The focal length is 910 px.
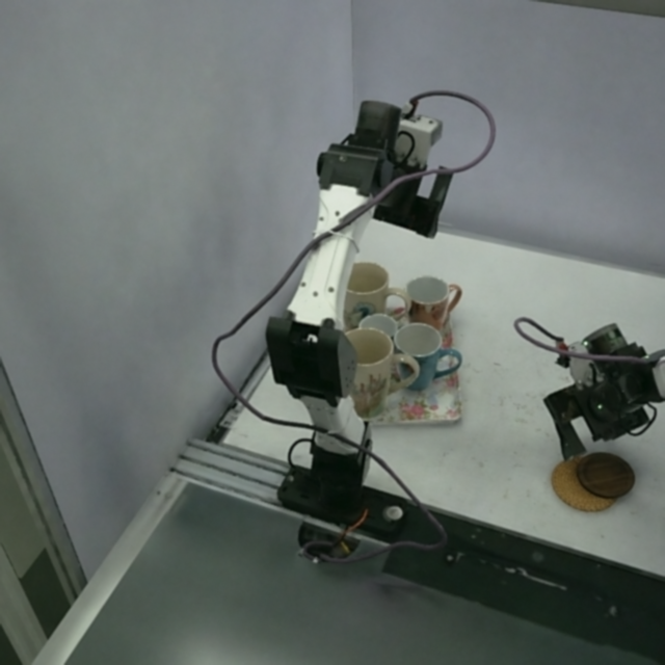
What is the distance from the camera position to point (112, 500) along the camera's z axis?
4.474ft

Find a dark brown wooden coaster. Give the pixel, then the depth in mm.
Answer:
(599, 475), 1453 mm

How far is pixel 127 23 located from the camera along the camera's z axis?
1112 millimetres

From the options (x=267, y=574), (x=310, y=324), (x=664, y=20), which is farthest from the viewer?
(x=664, y=20)

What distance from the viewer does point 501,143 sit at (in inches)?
71.86

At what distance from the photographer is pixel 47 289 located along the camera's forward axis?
1.092m

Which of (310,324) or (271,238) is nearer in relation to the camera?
(310,324)

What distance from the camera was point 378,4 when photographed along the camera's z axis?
68.59 inches

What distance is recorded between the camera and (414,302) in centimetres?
164.3

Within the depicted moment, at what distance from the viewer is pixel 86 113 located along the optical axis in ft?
3.546

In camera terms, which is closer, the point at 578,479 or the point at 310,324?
the point at 310,324

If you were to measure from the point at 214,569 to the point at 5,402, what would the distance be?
43.5cm

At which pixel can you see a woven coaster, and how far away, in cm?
(573, 497), 143.0 cm

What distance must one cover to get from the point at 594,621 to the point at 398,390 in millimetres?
484

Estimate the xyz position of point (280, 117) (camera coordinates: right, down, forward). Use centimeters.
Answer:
(-9.2, -37.5, 158.5)

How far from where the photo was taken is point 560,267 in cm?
186.5

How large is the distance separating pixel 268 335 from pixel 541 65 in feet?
3.016

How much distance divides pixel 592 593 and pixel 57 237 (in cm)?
88.6

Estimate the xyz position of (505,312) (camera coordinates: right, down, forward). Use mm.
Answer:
(337, -39, 1769)

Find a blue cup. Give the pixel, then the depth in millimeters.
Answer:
(431,352), 1541 millimeters
